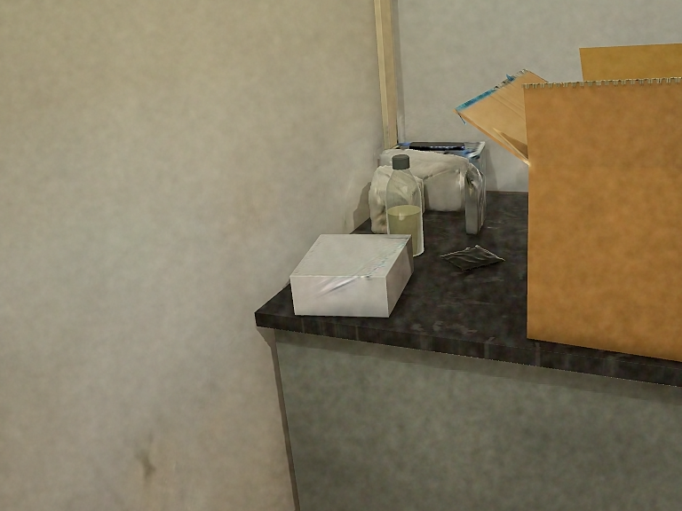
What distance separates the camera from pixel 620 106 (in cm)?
69.3

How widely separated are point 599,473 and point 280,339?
0.49 m

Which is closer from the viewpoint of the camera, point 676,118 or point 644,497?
point 676,118

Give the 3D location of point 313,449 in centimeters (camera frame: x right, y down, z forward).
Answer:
(-4.4, 31.9, 109.2)

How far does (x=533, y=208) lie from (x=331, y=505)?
24.89 inches

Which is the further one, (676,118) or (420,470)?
(420,470)

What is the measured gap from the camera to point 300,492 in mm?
1144

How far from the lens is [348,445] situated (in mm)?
1056

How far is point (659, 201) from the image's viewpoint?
721mm

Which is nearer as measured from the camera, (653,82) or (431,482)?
(653,82)

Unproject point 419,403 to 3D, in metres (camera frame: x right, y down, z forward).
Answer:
(0.114, 0.215, 0.966)

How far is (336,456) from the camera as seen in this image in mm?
1076

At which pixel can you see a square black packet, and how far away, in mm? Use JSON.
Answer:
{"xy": [476, 257], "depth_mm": 1102}

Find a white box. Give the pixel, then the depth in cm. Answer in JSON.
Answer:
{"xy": [322, 289], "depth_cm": 95.4}

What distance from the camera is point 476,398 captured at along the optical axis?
0.92 m

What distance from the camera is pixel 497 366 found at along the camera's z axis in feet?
2.92

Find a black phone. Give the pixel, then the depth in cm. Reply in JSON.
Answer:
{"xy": [456, 145], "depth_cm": 137.5}

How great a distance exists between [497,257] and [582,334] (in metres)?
0.31

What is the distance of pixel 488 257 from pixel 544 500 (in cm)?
38.1

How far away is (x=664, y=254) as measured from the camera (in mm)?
739
